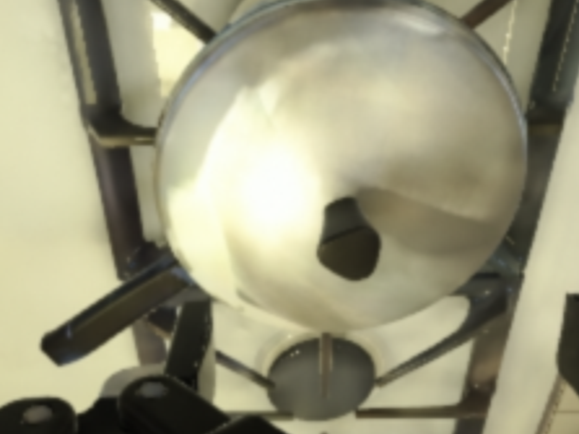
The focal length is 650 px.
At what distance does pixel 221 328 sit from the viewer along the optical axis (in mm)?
467

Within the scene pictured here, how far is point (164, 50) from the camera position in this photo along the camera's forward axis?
356 mm

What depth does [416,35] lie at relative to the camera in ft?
0.797

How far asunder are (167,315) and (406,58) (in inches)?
9.68

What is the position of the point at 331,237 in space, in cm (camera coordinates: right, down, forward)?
(1.4, 0.9, 24.0)

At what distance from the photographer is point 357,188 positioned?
264 mm

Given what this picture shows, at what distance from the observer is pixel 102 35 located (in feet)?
1.086

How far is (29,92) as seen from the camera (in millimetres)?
349

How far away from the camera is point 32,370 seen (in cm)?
46.1

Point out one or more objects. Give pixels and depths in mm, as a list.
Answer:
- silver lid (385,185): 265 mm

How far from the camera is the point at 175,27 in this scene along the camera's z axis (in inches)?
13.78

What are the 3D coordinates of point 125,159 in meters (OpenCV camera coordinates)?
(-0.095, -0.031, 0.370)
